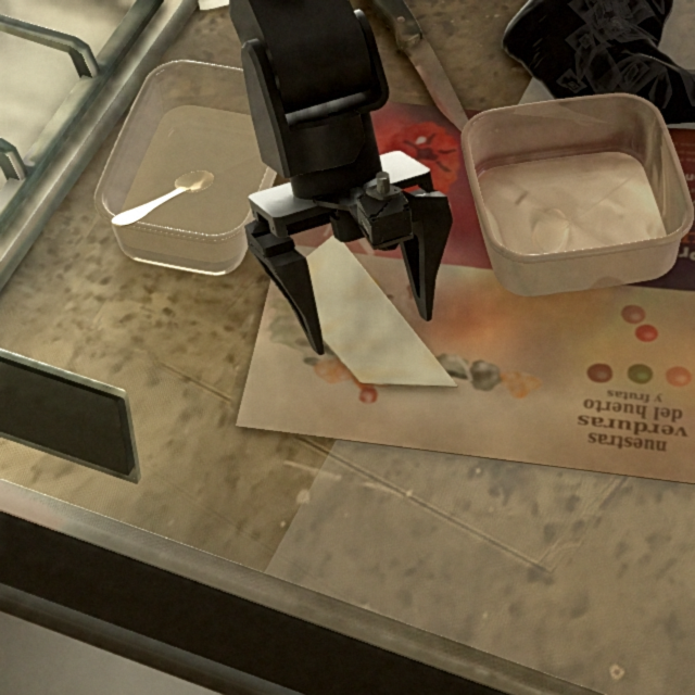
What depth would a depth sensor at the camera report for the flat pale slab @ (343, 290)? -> 1.55 m
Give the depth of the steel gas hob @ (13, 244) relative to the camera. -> 1.57 m
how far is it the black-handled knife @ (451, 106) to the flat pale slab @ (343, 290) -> 0.18 m
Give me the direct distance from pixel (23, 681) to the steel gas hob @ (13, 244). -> 0.43 m
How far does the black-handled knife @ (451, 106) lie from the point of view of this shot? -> 1.65 m
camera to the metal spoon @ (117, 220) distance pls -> 1.51 m
